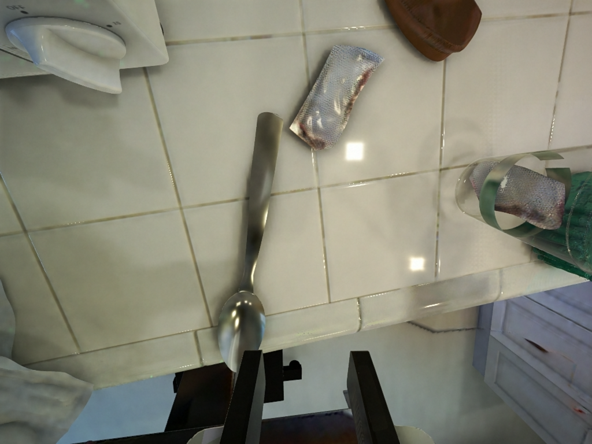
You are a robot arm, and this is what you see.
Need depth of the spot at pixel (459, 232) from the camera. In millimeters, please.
240 mm.

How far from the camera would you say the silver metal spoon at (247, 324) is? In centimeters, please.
22.4 cm.

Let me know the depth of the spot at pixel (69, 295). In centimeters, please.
19.8 cm.

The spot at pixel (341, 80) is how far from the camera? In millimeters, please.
177 mm.

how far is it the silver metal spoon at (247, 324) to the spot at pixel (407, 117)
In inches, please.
8.9 in.

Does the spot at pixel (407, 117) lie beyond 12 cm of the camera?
Yep.

